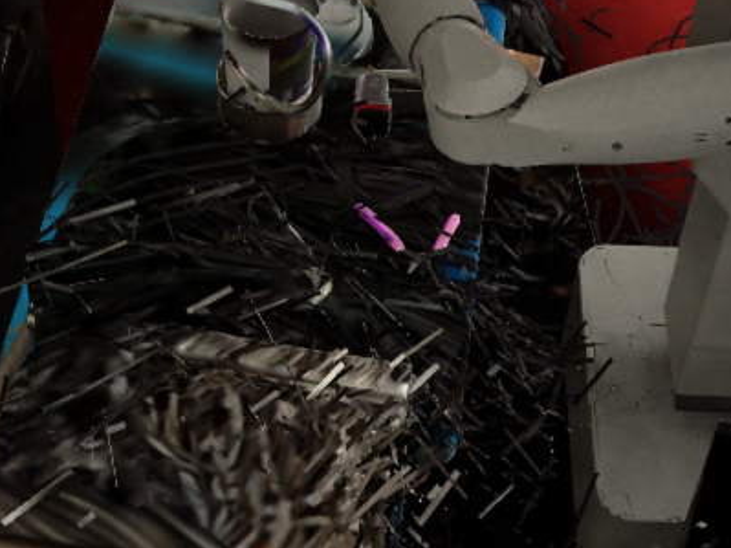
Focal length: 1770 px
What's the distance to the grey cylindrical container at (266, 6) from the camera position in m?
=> 2.52 metres
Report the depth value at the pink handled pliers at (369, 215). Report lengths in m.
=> 2.41 metres
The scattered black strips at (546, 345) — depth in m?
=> 2.43 metres
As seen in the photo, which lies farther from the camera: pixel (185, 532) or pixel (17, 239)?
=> pixel (17, 239)
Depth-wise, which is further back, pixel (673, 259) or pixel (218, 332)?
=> pixel (673, 259)
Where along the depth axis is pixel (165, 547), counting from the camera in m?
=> 2.00 metres
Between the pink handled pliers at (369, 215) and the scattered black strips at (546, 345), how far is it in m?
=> 0.30 metres
